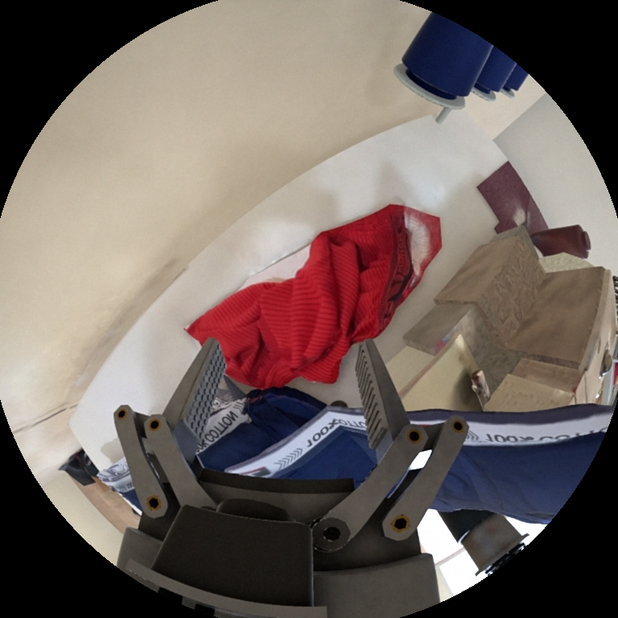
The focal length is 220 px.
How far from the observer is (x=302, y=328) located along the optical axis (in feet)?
0.761

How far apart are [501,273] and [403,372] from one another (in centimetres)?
15.8

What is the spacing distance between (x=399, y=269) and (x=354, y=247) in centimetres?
5.9

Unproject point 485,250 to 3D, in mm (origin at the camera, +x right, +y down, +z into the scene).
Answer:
(244, -81, 231)

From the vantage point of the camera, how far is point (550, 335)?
4.54 inches

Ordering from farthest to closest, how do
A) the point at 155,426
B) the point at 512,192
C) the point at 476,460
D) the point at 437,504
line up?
the point at 512,192 > the point at 437,504 > the point at 476,460 > the point at 155,426

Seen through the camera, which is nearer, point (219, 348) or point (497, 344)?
point (219, 348)

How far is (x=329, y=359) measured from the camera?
0.772ft

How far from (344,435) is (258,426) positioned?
0.331 ft

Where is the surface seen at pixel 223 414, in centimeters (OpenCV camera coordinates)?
(-9.5, 11.7, 21.5)

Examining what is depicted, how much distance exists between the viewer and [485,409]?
136mm

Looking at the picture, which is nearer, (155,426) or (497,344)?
(155,426)

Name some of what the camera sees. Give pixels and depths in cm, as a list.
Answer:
- navy blue shorts (275, 422): 22.6 cm
- navy thread cone (428, 88): 11.1 cm
- red ribbed garment (308, 310): 23.2 cm

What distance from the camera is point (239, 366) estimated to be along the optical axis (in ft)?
0.827

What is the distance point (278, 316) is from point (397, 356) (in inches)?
5.96

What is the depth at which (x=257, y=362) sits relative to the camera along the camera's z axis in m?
0.252

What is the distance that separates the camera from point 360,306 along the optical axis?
0.226 meters

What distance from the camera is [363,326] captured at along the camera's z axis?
0.738ft
